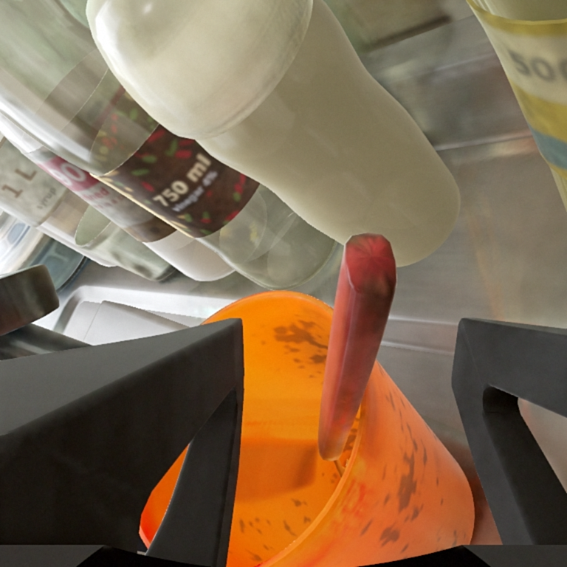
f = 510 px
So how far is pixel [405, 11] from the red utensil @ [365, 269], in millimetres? As the crow flies, pixel [405, 11] to the red utensil @ [365, 269] is 220 millimetres.
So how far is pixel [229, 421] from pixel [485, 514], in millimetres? As the crow flies, pixel [229, 421] to pixel [485, 514] is 160 millimetres.
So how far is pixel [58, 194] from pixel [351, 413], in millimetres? As the crow flies, pixel [58, 194] to pixel [351, 413] is 361 millimetres.
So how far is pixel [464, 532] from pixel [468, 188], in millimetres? As the crow flies, pixel [464, 532] to pixel [468, 188] is 160 millimetres.
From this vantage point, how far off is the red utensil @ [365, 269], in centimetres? From where the picture was taken, the red utensil @ [365, 269] is about 7 centimetres away.
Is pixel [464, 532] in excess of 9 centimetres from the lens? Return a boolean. true
